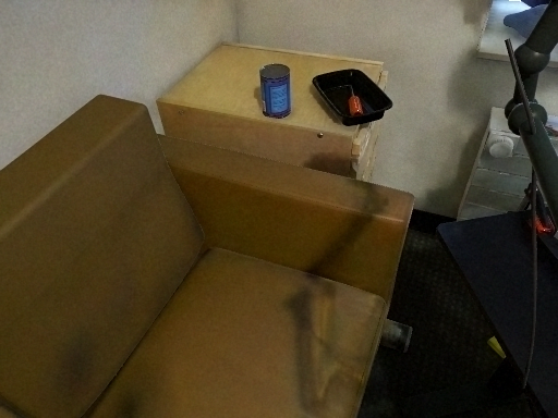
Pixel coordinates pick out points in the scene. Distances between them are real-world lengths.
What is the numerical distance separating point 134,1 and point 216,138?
1.264 ft

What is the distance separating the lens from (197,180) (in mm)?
1059

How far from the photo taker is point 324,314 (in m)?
1.005

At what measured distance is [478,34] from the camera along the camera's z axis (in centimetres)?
121.8

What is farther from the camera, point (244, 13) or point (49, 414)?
point (244, 13)

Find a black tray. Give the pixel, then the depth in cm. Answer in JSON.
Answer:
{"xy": [376, 99], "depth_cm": 110.9}

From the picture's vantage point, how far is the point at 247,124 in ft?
3.691

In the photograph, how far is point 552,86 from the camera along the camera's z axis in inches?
48.57

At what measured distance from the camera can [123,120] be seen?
89.5 cm

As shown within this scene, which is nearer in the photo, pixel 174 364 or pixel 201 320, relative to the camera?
pixel 174 364

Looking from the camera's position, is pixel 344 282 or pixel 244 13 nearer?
pixel 344 282

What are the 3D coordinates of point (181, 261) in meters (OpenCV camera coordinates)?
(-0.248, 0.135, 1.095)

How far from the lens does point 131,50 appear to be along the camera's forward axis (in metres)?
1.049

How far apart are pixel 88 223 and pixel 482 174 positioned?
3.785ft

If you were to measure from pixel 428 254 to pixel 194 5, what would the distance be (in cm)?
122.7

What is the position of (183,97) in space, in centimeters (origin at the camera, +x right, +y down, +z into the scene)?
(-26.6, -31.1, 119.9)

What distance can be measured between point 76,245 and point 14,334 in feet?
0.588

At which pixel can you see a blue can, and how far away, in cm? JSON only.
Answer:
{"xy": [276, 93], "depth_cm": 105.3}

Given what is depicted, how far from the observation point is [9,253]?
27.52 inches
